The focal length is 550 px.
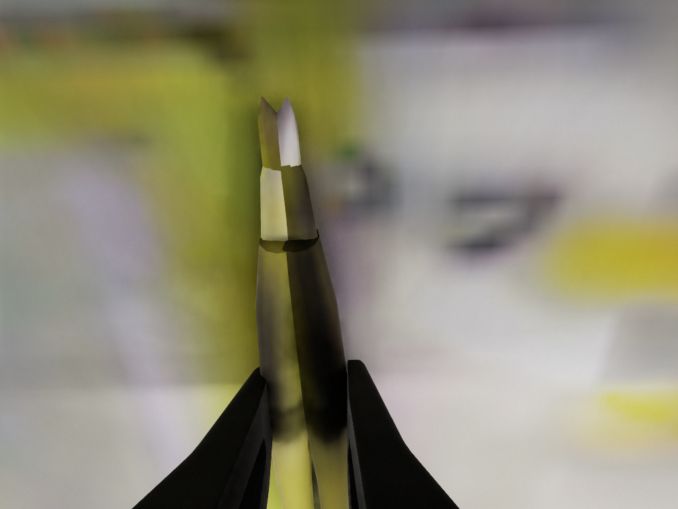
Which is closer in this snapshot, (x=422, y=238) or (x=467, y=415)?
(x=422, y=238)

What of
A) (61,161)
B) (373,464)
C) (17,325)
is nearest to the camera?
(373,464)

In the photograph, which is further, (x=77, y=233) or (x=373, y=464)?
(x=77, y=233)

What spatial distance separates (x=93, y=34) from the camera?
8.7 centimetres

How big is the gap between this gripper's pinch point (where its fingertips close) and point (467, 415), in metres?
0.043

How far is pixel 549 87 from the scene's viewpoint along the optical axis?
9.1 centimetres

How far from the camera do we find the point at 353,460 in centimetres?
9.3

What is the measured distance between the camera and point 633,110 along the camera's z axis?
0.307 feet

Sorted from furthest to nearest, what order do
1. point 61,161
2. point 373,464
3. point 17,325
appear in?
point 17,325 → point 61,161 → point 373,464

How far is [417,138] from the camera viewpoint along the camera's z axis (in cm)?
9.7

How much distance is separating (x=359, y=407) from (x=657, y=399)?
3.28 inches

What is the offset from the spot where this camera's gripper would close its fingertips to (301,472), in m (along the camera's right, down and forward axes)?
(-0.002, 0.023, 0.008)

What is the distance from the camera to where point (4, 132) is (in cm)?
9.7

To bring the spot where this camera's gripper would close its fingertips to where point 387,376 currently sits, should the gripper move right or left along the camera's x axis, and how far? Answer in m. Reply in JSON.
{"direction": "right", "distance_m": 0.018}

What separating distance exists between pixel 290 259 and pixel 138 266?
3.7 centimetres

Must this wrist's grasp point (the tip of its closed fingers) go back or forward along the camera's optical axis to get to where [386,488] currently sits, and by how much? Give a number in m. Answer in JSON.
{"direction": "back", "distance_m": 0.048}

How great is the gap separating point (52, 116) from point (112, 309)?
0.142 ft

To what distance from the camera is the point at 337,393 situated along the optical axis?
11.4 cm

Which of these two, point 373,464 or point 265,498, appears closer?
point 373,464

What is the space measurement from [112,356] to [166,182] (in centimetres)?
4.9

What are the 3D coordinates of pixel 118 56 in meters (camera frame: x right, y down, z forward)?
(-0.036, -0.032, 0.089)

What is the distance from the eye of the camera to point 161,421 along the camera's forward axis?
139 millimetres

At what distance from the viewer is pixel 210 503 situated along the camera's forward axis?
2.93 inches

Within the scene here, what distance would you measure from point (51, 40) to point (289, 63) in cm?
3.8

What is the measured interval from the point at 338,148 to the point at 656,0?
2.15 inches

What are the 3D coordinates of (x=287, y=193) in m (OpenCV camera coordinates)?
(-0.009, -0.010, 0.092)

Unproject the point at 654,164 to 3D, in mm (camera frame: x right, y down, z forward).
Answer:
(57, -16, 99)
